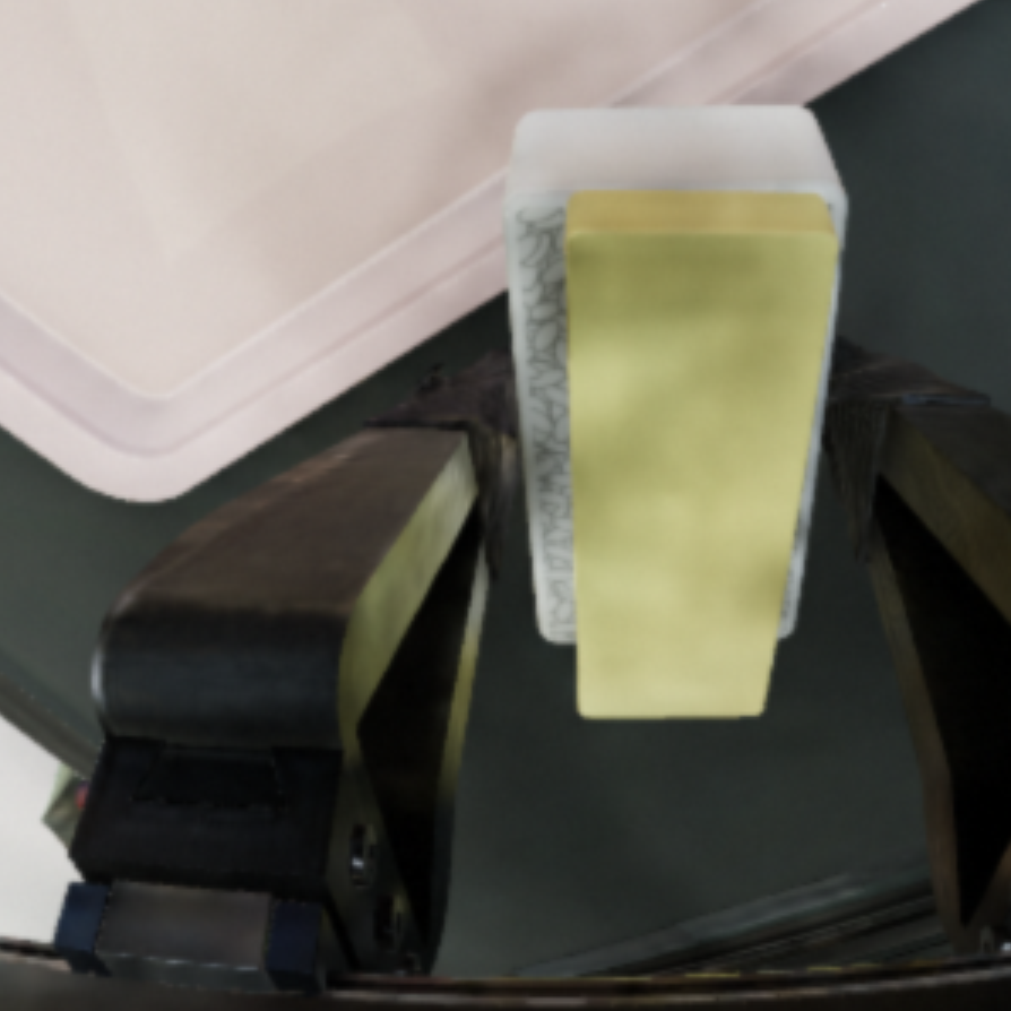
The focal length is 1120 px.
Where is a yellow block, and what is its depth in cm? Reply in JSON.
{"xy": [714, 310], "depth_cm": 10.9}
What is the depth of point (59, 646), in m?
0.248
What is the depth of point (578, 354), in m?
0.112
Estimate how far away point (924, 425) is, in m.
0.112
